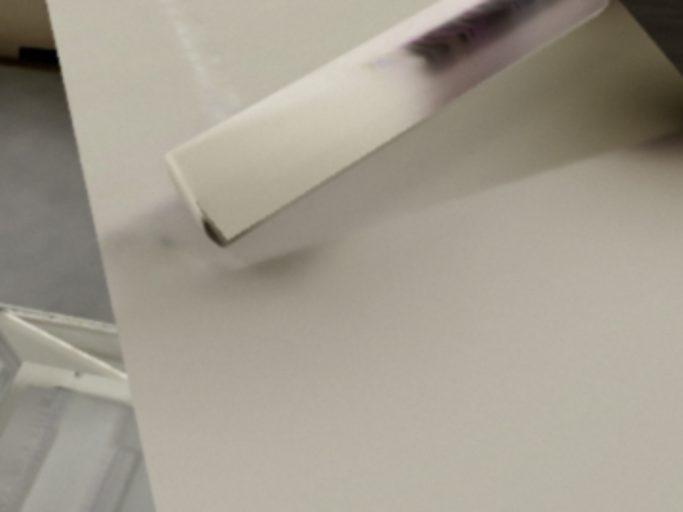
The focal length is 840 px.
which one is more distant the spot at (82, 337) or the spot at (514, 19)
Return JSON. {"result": "spot at (82, 337)"}
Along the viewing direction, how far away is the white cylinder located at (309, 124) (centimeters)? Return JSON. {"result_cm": 39.4}
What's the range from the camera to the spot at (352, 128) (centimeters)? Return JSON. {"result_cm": 40.3}
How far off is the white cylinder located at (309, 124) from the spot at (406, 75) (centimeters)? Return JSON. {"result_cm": 5.8}
